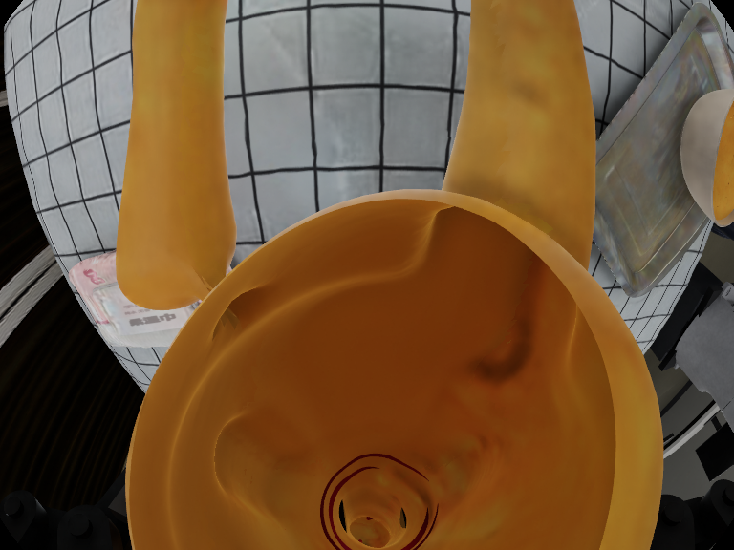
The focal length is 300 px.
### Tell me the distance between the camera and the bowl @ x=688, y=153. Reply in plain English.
0.118 metres, roughly.

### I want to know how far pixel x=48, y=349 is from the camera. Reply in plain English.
The camera is 0.281 metres from pixel x=48, y=349.

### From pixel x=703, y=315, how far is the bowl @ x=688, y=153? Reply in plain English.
It's about 0.335 metres.

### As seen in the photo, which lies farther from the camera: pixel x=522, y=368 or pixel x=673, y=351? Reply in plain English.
Pixel x=673, y=351 is more distant.

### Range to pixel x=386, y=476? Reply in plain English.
About 0.102 metres from the camera.

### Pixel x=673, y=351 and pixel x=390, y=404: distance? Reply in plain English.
My estimate is 0.547 metres.

